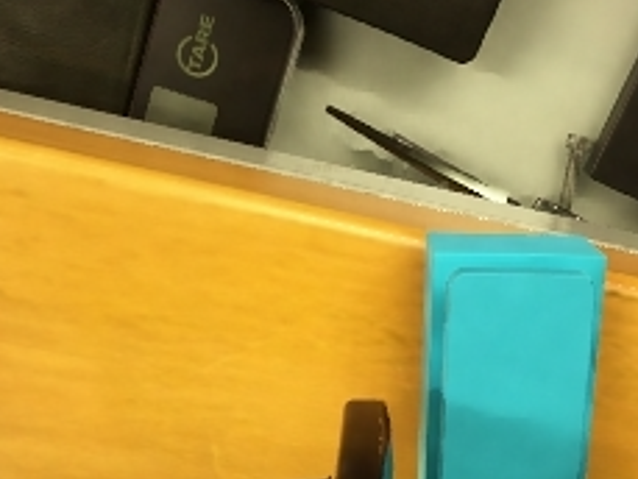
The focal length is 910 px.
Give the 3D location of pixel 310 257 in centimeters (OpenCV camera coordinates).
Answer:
(-0.1, 0.4, 18.4)

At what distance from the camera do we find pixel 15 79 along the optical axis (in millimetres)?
308

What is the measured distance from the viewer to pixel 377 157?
331 mm

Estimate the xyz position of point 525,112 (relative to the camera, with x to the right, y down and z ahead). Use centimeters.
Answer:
(7.4, -4.5, 32.5)

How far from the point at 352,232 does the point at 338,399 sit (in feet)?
0.117

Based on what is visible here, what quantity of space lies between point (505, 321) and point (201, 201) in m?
0.064

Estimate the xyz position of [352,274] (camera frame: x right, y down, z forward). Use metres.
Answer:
(0.007, 0.007, 0.185)

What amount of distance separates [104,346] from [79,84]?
140mm

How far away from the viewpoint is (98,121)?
23.4 centimetres

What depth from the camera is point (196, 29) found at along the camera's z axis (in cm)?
30.4

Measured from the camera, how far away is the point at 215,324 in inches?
7.41

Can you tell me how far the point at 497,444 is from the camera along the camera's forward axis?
0.165 m

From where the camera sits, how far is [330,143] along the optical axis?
0.331 metres

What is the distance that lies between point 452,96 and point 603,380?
6.34 inches

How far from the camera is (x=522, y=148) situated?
328mm

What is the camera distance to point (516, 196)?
0.331m
